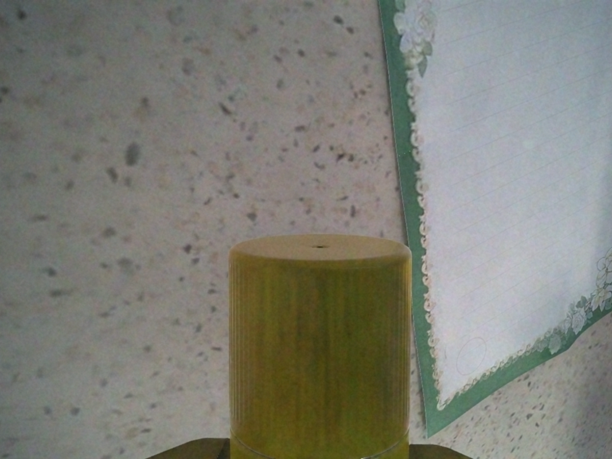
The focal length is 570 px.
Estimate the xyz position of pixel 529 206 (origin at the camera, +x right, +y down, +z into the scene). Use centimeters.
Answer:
(8.9, -0.9, 22.2)

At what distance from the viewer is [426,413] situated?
0.741 feet

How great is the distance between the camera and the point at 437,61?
17.4 cm

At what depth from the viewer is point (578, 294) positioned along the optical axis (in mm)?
262

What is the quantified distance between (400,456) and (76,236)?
0.095 meters

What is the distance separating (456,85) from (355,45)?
0.042 metres

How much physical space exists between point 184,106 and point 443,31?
84mm

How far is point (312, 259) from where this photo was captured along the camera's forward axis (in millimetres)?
66

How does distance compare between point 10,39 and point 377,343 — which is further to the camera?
point 10,39

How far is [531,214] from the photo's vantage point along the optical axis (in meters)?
0.225

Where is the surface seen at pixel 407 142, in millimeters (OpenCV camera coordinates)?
(32, -28, 178)

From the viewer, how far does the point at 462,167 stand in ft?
0.640

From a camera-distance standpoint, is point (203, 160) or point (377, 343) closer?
point (377, 343)

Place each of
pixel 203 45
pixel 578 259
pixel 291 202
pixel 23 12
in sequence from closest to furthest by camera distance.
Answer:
pixel 23 12
pixel 203 45
pixel 291 202
pixel 578 259

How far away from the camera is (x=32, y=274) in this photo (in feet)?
0.436

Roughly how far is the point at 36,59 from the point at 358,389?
9.8 cm

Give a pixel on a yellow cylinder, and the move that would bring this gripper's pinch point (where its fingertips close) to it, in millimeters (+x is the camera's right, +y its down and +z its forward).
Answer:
(311, 388), offset (-2, -20, -24)

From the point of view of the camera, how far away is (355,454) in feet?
0.224
